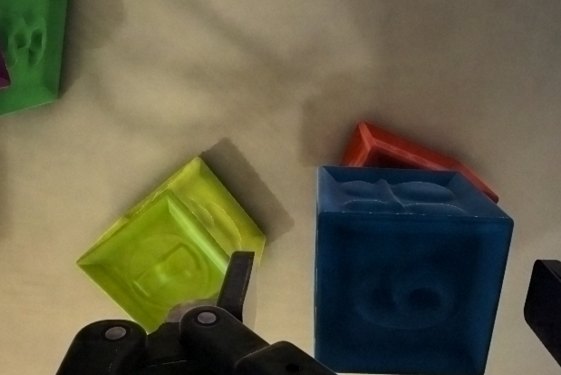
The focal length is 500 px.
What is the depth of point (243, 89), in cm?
23.3
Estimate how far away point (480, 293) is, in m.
0.151
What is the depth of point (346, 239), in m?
0.146
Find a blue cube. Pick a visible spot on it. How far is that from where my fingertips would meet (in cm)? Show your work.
Where the fingertips would meet: pixel (388, 268), depth: about 17.1 cm
Blue cube: pixel (417, 284), depth: about 14.9 cm
Forward = object depth - fingertip depth = 14.9 - 17.1 = -2.2 cm
Right of the fingertips: about 0.5 cm
Down from the fingertips: about 0.4 cm
Total distance = sqrt(forward^2 + right^2 + down^2) = sqrt((-2.2)^2 + 0.5^2 + 0.4^2) = 2.3 cm
